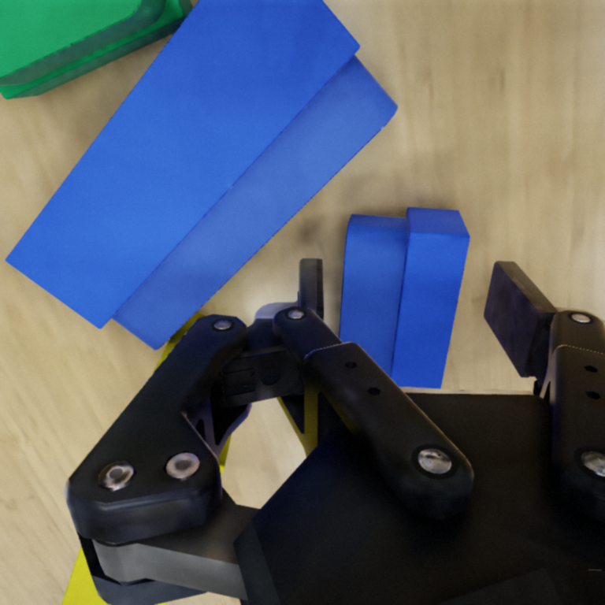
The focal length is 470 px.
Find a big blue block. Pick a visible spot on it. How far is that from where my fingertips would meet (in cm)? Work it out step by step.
Where the fingertips would meet: pixel (404, 283), depth ≈ 16.8 cm
Big blue block: pixel (224, 159), depth ≈ 14.1 cm
Ahead = object depth − fingertip depth = 14.1 − 16.8 = -2.7 cm
Right of the fingertips ≈ -6.0 cm
Down from the fingertips ≈ -3.6 cm
Straight-line distance = √(ahead² + right² + down²) = √((-2.7)² + (-6.0)² + (-3.6)²) = 7.5 cm
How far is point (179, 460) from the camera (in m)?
0.076
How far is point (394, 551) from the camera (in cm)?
6.5
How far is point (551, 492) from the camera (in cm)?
7.4
